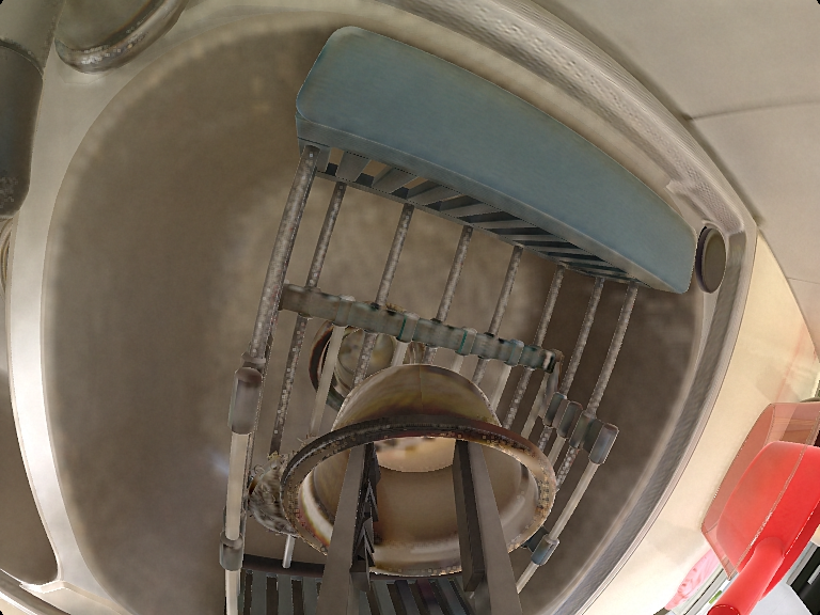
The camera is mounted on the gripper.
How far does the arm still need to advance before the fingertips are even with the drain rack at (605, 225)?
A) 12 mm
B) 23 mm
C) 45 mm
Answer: C
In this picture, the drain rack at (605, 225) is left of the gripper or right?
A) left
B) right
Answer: B
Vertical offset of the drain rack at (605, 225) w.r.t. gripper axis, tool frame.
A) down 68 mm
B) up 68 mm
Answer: B
